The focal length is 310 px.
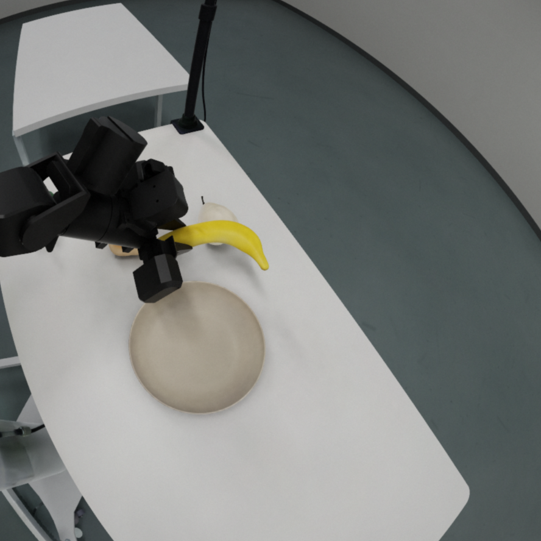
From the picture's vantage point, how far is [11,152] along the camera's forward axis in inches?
53.99

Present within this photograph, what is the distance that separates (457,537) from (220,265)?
6.242 feet

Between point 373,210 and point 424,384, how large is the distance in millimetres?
1142

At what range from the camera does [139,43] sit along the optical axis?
36.97 inches

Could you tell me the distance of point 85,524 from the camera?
739mm

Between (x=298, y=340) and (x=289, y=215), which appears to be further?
(x=289, y=215)

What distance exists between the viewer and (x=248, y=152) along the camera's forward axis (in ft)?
6.129

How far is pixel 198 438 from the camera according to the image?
0.427 meters

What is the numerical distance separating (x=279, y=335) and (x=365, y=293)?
1158 mm

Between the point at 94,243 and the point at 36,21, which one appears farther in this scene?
the point at 36,21

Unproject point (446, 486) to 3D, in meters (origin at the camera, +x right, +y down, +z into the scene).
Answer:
(0.373, 0.469, 0.473)

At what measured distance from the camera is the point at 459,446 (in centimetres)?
129.3

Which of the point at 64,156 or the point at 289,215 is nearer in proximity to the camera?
the point at 64,156

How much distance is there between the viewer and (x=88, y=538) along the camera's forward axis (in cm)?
71.1

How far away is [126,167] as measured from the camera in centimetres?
26.3

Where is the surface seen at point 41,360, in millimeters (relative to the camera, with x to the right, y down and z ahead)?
(-385, 150, 404)

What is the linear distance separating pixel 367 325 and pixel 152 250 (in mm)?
1347
